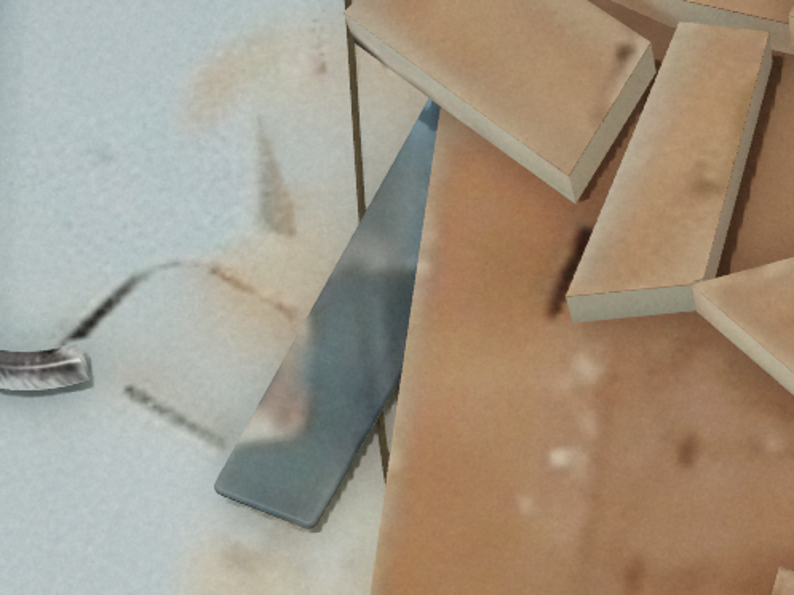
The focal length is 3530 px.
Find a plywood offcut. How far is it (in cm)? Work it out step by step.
Position in the image: (654, 205)
Edges: (628, 316), (747, 28)
Span in the image = sqrt((747 - 628)^2 + (316 - 28)^2) = 312 px
Real span ≈ 5.9 cm
Depth = focal length * real span / span in the image = 3530 * 5.9 / 312 = 66.8 cm
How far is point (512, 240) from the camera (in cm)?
66.6
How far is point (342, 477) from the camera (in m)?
0.699
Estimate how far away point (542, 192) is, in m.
0.669
